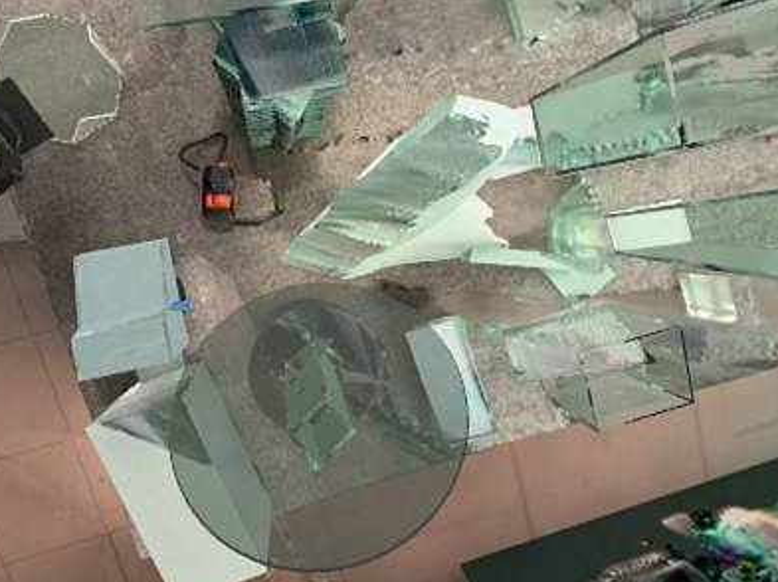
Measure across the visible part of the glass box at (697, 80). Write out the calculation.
Real size ≈ 11.5 cm
Endpoints: (685, 20), (712, 146)
Size in pixels = √((712 − 685)² + (146 − 20)²) = 129 px
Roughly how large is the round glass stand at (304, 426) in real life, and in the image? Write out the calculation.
Real size ≈ 28.3 cm
Endpoints: (168, 426), (469, 426)
Size in pixels = 469 − 168 = 301 px
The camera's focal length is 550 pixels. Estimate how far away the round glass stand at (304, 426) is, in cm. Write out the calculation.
Distance = focal length × real size / size in pixels = 550 × 28.3 / 301 = 51.7 cm
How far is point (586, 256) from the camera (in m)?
0.794
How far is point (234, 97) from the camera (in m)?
0.609
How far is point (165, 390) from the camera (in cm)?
61.1
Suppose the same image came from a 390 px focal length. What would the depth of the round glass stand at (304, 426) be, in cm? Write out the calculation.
Distance = focal length × real size / size in pixels = 390 × 28.3 / 301 = 36.7 cm
